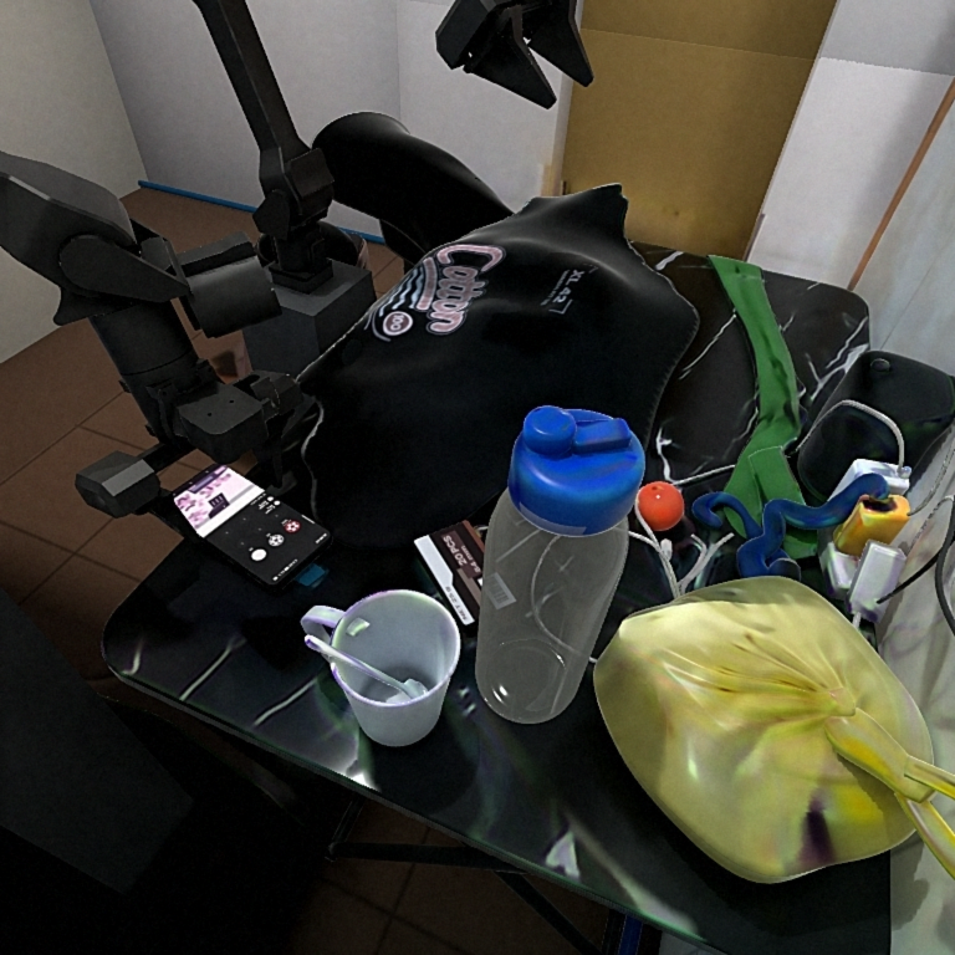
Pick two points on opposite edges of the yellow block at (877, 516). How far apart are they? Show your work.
True size: about 6.3 cm
Edges: (849, 554), (895, 495)
Size in the image = sqrt((895 - 849)^2 + (554 - 495)^2) = 75 px
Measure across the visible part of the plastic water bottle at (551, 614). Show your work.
True size: about 7.3 cm
Edges: (481, 596), (601, 627)
Size in the image = sqrt((601 - 481)^2 + (627 - 596)^2) = 124 px
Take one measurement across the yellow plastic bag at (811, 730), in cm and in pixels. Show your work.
True size: about 17.1 cm
Edges: (684, 834), (889, 668)
Size in the image = sqrt((889 - 684)^2 + (834 - 668)^2) = 264 px
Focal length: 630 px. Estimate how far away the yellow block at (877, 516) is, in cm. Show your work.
Distance from the camera = focal length * true size / size in the image = 630 * 6.3 / 75 = 52.9 cm
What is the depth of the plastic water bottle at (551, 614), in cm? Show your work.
Distance from the camera = focal length * true size / size in the image = 630 * 7.3 / 124 = 37.1 cm
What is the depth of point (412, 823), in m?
0.994
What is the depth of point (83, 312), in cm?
44.0
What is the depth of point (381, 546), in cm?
56.3
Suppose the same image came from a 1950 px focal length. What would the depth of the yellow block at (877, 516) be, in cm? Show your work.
Distance from the camera = focal length * true size / size in the image = 1950 * 6.3 / 75 = 163.8 cm
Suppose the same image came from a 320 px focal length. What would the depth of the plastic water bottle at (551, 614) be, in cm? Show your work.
Distance from the camera = focal length * true size / size in the image = 320 * 7.3 / 124 = 18.8 cm
